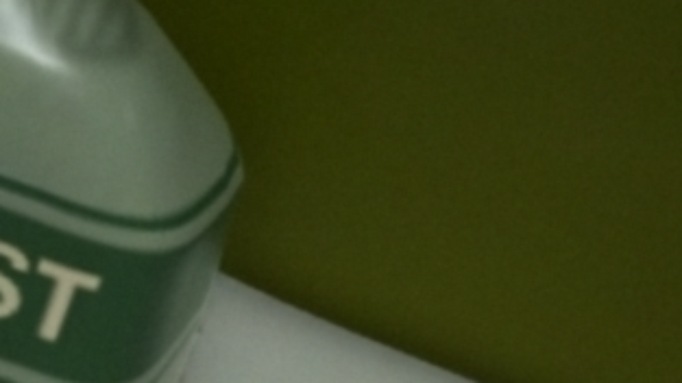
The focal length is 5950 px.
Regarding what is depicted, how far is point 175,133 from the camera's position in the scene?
559 millimetres

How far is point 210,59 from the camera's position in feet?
1.99

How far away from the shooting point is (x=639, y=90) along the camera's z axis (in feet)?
1.96

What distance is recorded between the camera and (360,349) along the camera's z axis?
0.62 metres

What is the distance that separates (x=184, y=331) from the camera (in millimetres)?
579

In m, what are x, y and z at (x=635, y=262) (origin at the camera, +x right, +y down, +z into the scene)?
(0.030, 0.007, 0.607)

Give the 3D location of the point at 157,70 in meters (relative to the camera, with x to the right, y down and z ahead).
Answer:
(-0.017, -0.011, 0.559)

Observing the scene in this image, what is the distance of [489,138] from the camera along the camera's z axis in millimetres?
603

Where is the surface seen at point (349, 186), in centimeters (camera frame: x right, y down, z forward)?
(0.1, -0.1, 60.8)

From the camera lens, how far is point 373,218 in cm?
61.0

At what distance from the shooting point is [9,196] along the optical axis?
0.56 m

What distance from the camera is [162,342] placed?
572 millimetres
